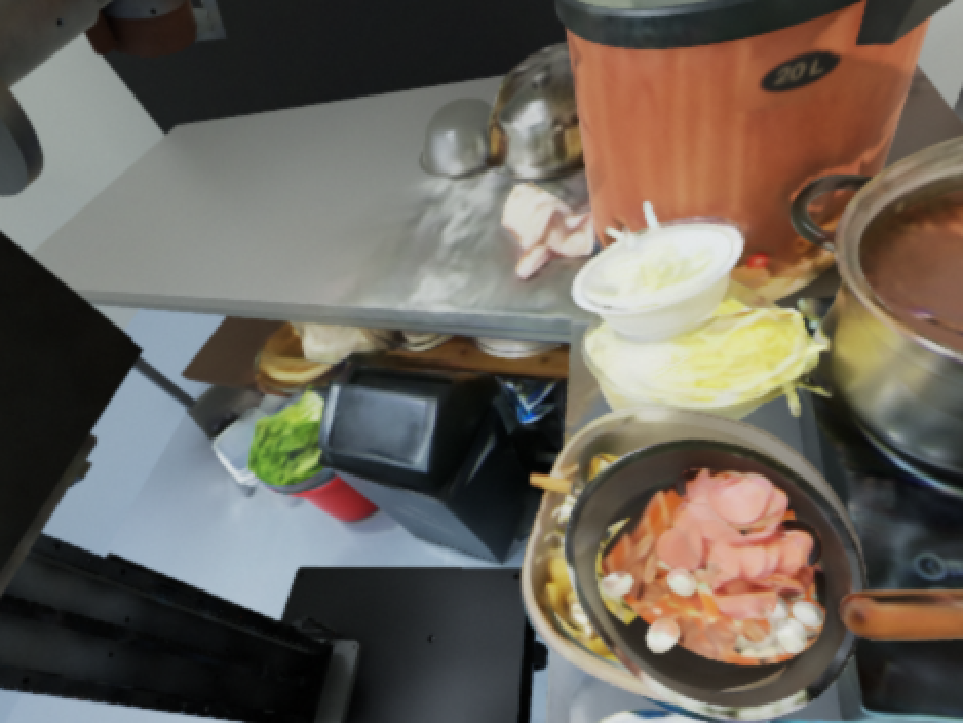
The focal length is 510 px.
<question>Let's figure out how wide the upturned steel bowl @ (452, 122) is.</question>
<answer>approximately 13.7 cm</answer>
